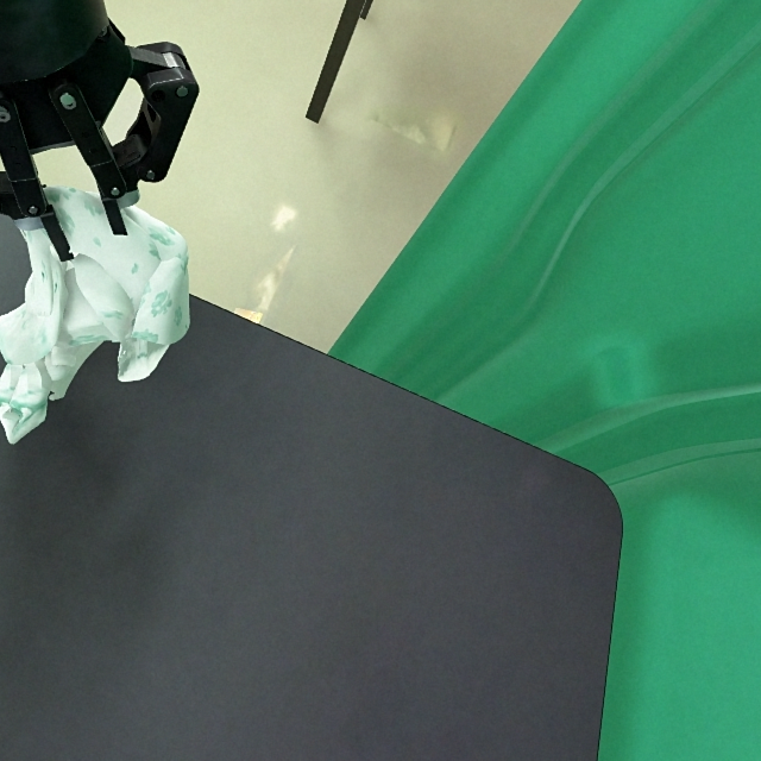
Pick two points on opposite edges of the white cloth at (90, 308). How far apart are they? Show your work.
Physical span ≈ 14.4 cm
Edge pixels: (35, 427), (137, 208)
Apparent span = √((137 - 35)² + (427 - 208)²) = 242 px
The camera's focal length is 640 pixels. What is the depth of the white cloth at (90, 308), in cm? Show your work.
Distance from the camera = focal length × physical span / apparent span = 640 × 14.4 / 242 = 38.1 cm
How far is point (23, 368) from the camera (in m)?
0.365
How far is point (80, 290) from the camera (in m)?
0.357
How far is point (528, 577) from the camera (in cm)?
59.8
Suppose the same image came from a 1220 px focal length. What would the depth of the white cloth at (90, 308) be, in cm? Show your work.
Distance from the camera = focal length × physical span / apparent span = 1220 × 14.4 / 242 = 72.6 cm
